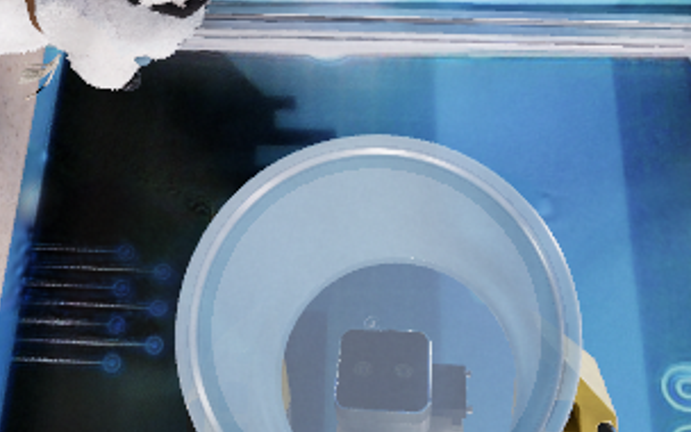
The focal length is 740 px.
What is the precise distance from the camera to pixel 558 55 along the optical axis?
81.8cm

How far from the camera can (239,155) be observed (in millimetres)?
775

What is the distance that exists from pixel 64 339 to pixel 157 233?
136mm

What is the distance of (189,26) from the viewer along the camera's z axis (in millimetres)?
425

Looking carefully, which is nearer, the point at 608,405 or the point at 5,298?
the point at 608,405

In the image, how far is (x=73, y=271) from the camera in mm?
733

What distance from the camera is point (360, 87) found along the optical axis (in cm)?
80.1

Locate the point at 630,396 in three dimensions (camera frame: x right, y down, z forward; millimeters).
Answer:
(265, 167, 711)

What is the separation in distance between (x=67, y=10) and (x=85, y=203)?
0.40 m

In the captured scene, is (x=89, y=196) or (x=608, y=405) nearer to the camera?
(x=608, y=405)

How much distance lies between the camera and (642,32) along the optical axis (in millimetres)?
779

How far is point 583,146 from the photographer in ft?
2.58

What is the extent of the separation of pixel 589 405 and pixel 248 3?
0.65 metres

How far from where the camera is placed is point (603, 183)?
77.4 cm

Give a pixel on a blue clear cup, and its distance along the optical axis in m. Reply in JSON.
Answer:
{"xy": [369, 317], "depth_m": 0.121}

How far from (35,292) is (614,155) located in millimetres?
608

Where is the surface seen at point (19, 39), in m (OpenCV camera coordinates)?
(-0.190, -0.103, 0.417)
